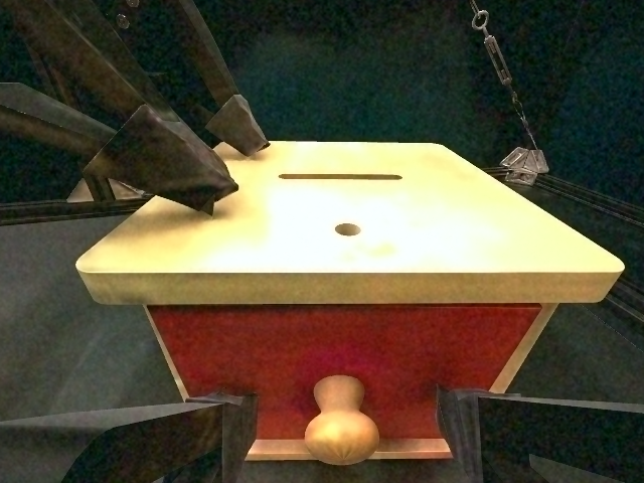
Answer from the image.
Query: How far is it from the surface at (30, 292) over to the surface at (446, 259) (meters)?
Result: 0.303 meters
Query: How far is it from the surface at (611, 33) over to the surface at (310, 371) (meters)?
Result: 0.529 meters
Query: How far is it from the surface at (605, 214) over to the surface at (618, 138) (meters)?
Result: 0.100 meters
Query: Estimate the camera's range to the surface at (340, 422). Answer in meters.
Result: 0.086 meters
Query: What distance is the surface at (618, 138) from the camera at (meters)?
Result: 0.362 meters
Query: which is deeper the surface at (605, 214) or the surface at (310, 371)
Result: the surface at (605, 214)
